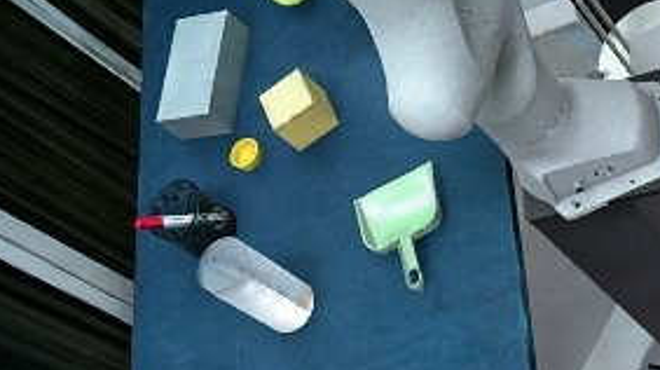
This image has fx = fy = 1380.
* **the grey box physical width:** 0.12 m
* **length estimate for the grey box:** 0.20 m
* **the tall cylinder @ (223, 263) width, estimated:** 0.07 m
